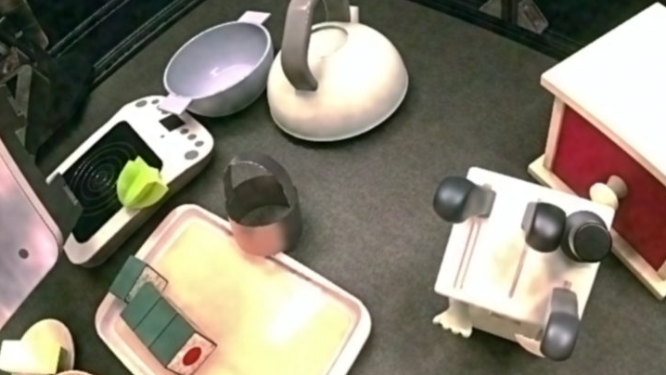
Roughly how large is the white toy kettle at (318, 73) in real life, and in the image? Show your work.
True size: about 12.2 cm
Opposite edges: (271, 114), (372, 28)
Size in the image = sqrt((372 - 271)^2 + (114 - 28)^2) = 133 px
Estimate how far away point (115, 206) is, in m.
0.400
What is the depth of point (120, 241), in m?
0.398
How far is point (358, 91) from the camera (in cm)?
39.6
